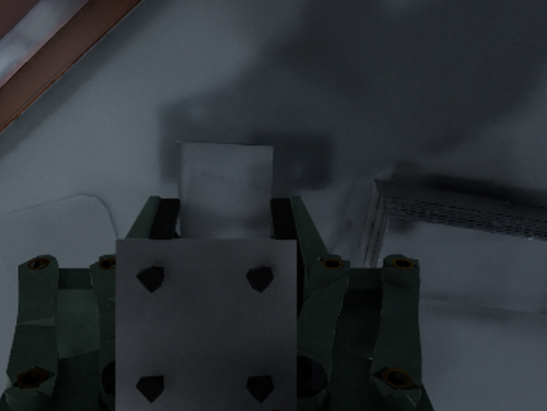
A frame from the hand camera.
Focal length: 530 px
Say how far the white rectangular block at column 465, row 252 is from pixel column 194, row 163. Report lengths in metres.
0.116 meters.
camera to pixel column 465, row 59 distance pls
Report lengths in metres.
0.225 meters.
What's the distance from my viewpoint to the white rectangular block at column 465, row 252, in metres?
0.221 meters.
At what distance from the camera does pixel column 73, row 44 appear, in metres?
0.196 meters.
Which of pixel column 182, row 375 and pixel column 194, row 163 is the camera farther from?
Pixel column 194, row 163.
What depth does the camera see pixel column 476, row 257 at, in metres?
0.222 meters.
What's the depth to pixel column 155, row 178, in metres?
0.236 meters.
